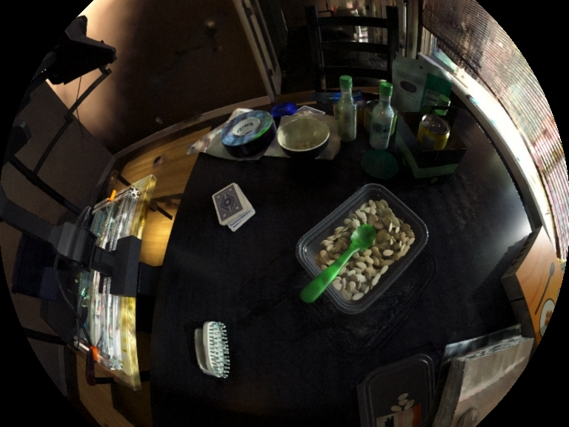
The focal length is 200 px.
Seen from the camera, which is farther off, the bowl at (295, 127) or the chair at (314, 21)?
The chair
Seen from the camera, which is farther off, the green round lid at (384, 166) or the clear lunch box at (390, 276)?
The green round lid
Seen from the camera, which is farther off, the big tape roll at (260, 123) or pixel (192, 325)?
The big tape roll at (260, 123)
